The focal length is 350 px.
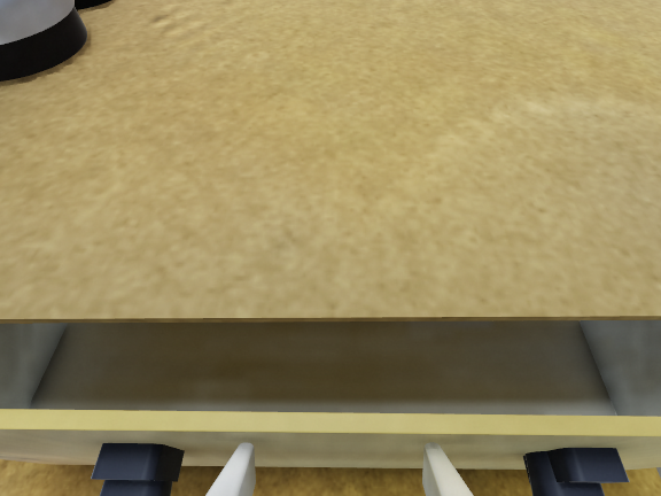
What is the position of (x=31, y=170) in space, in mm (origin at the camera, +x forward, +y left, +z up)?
(138, 114, 30)

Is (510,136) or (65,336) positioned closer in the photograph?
(510,136)

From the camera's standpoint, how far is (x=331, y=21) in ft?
0.685

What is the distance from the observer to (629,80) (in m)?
0.172

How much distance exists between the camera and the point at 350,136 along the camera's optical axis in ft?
0.487

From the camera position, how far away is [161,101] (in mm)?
163

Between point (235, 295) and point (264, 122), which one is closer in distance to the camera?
point (235, 295)

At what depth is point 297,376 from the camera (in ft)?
0.733

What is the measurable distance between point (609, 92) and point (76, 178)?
0.775ft

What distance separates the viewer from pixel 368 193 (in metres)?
0.130

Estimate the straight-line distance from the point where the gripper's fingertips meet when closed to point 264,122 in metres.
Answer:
0.137

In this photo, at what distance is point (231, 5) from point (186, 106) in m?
0.106

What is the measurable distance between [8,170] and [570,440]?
22.4cm

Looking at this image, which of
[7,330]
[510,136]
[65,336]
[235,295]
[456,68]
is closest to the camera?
[235,295]

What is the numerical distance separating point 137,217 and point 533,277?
132 millimetres

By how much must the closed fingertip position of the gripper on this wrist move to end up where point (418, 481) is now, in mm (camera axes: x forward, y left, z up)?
(131, -61, -94)

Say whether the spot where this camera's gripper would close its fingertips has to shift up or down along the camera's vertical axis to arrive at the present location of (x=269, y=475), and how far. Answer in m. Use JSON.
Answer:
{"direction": "down", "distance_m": 0.091}

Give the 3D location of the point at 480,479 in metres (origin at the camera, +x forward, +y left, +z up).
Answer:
(0.255, -0.109, -0.168)

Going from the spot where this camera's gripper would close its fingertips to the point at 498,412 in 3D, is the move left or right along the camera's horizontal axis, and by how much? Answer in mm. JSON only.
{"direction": "right", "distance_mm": 98}

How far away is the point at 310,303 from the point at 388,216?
0.139ft

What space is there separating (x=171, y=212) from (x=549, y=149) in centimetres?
14.9

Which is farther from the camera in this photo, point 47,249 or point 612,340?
point 612,340

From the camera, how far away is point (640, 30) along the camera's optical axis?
7.95 inches

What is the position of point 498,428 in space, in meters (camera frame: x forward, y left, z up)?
(0.108, -0.052, -0.056)

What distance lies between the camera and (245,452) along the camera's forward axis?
11.7cm

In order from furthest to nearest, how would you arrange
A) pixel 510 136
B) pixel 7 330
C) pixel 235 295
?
pixel 7 330, pixel 510 136, pixel 235 295

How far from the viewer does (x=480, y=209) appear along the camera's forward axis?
12.5 centimetres
